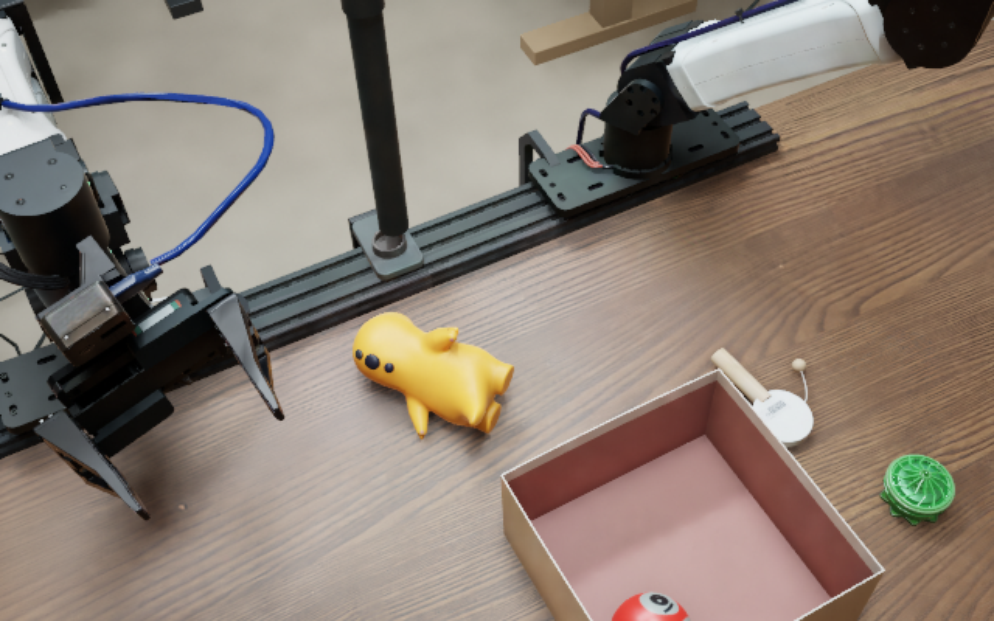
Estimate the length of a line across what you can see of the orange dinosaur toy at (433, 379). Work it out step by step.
Physical size ≈ 13.6 cm
Edge pixels: (360, 329), (496, 422)
Apparent size = √((496 − 360)² + (422 − 329)²) = 165 px
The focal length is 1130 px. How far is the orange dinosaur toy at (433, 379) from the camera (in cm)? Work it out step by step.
Distance from the camera = focal length × physical size / apparent size = 1130 × 13.6 / 165 = 93.1 cm
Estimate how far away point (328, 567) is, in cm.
85.9
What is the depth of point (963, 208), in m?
1.07
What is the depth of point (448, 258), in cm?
103.0
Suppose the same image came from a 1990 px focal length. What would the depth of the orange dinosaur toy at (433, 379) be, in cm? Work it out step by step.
Distance from the camera = focal length × physical size / apparent size = 1990 × 13.6 / 165 = 164.0 cm
